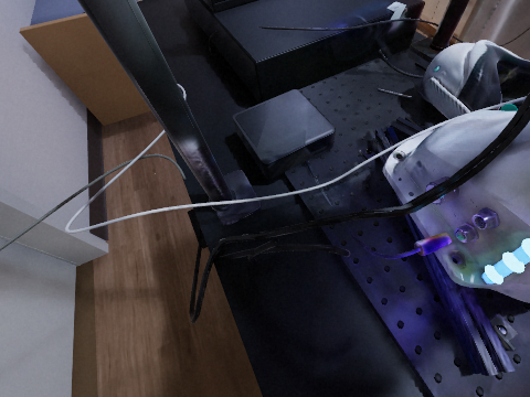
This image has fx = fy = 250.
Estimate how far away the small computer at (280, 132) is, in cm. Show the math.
Physical size ~ 12.2 cm
Endpoints: (247, 149), (320, 112)
Size in pixels = sqrt((320 - 247)**2 + (149 - 112)**2) = 82 px
Distance from the camera = focal length * physical size / size in pixels = 250 * 12.2 / 82 = 37.2 cm
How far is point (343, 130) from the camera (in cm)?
40.9
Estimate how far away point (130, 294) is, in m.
1.009
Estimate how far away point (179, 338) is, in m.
0.922
